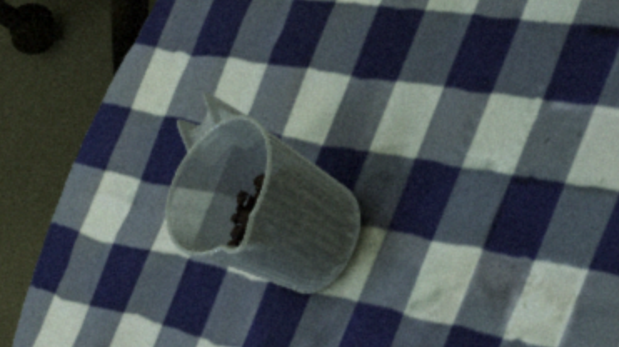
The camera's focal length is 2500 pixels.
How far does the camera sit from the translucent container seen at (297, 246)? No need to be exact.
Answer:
~1.4 meters
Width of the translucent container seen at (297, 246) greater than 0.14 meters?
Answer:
No
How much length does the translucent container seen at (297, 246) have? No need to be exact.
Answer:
~0.1 meters
